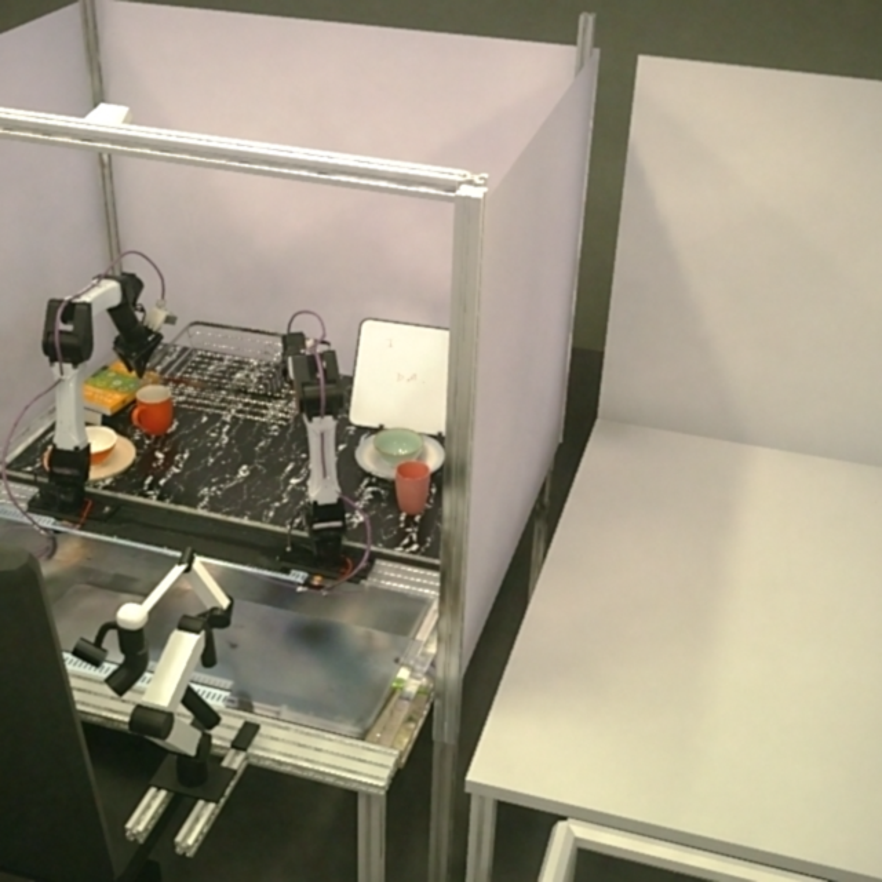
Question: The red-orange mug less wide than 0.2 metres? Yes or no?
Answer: yes

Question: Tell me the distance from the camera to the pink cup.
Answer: about 2.88 metres

